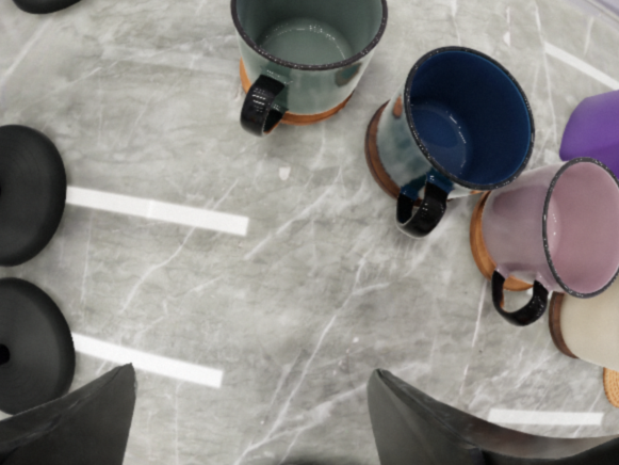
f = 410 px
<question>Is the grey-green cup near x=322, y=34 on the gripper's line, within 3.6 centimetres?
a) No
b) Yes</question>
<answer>a</answer>
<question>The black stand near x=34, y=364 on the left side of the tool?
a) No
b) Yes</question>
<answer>b</answer>
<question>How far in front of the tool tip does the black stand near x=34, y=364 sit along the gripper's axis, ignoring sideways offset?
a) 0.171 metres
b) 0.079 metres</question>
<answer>b</answer>
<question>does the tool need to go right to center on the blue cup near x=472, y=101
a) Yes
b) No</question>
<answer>a</answer>
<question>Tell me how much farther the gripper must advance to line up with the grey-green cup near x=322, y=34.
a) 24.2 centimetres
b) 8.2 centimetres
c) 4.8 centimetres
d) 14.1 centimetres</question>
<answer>a</answer>
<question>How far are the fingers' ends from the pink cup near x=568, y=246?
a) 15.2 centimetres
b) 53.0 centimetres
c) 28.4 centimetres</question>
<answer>c</answer>
